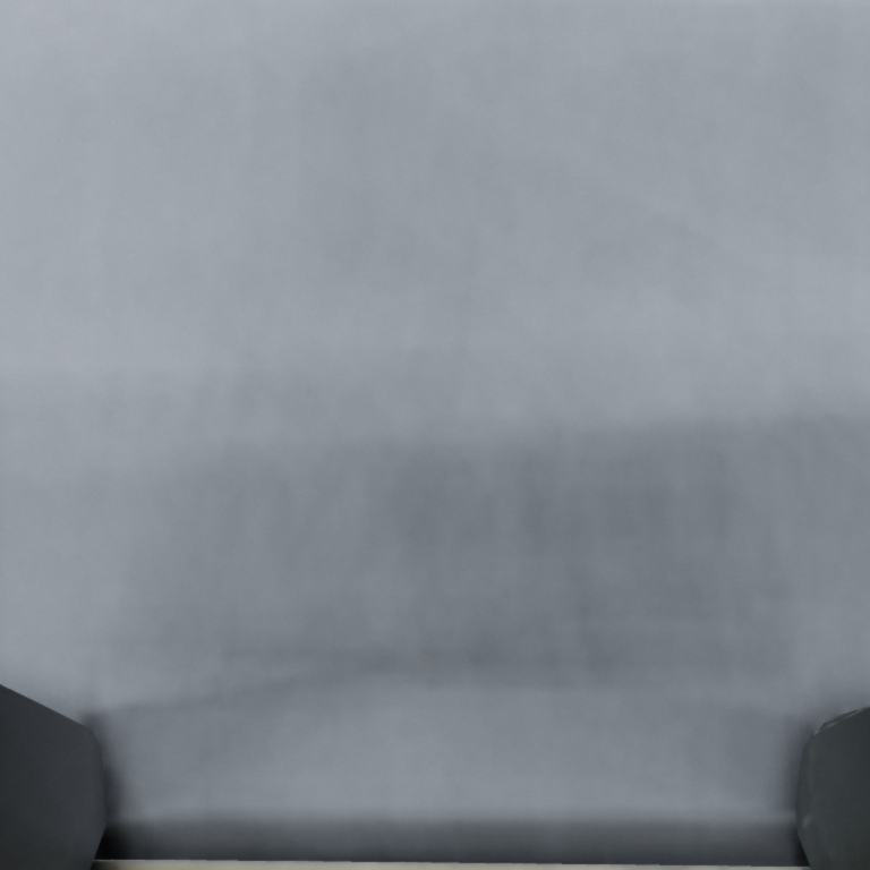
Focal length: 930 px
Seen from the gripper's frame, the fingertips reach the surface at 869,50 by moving 4.4 cm to the right, 5.9 cm up and 2.8 cm forward.
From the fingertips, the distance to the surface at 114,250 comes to 5.6 cm.
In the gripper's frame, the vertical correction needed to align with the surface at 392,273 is 3.8 cm up.
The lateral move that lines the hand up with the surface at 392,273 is 0.5 cm to the left.
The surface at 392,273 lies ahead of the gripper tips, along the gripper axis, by 2.0 cm.
